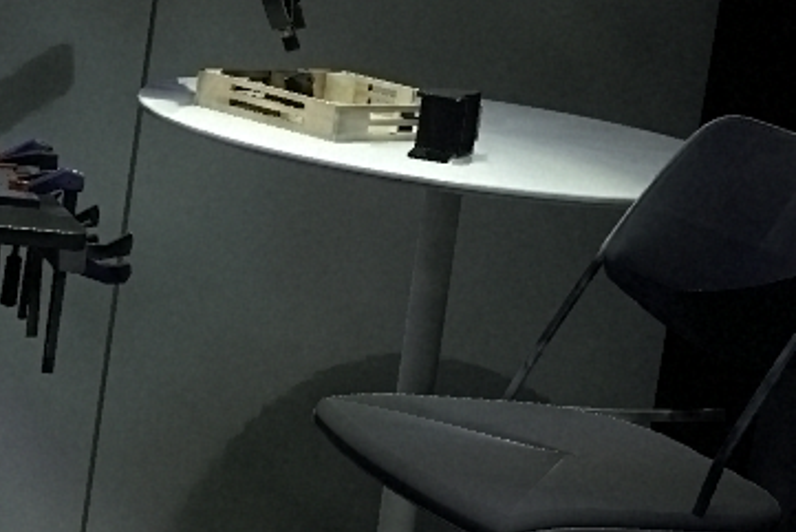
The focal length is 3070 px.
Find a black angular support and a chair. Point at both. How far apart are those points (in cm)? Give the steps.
Black angular support: pixel (448, 109), depth ≈ 419.1 cm
Chair: pixel (569, 488), depth ≈ 360.6 cm
Difference in the image plane ≈ 47.7 cm
Depth difference = 419.1 − 360.6 = 58.5 cm
Distance = √(difference in the image plane² + depth difference²) = √(47.7² + 58.5²) = 75.5 cm
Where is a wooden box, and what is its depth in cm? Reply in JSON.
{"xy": [351, 118], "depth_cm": 421.0}
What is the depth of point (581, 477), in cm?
366.7
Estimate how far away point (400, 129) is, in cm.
429.6
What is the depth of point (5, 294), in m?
4.265
